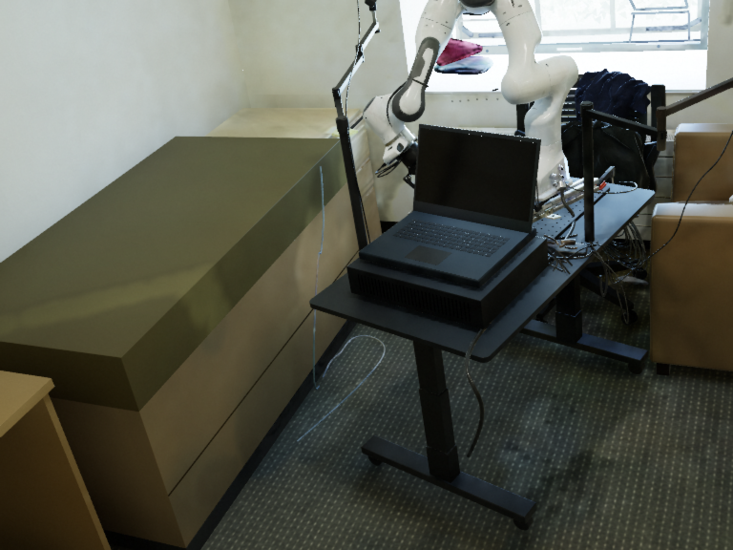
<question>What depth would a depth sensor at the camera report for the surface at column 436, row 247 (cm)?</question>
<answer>244 centimetres or so.</answer>
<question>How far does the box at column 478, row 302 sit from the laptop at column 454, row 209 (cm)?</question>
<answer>Roughly 42 centimetres in a straight line.</answer>
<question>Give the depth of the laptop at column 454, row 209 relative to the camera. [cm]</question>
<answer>Roughly 257 centimetres from the viewpoint.</answer>
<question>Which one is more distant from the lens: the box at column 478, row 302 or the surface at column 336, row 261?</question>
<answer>The surface at column 336, row 261 is the farther one.</answer>
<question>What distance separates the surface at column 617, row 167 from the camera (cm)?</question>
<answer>I'd estimate 327 centimetres.</answer>
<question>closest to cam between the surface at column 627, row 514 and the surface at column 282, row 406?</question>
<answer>It's the surface at column 627, row 514.</answer>
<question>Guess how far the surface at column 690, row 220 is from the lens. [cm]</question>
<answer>Close to 274 centimetres.</answer>
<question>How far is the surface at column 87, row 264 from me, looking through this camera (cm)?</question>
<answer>It's roughly 278 centimetres from the lens.</answer>
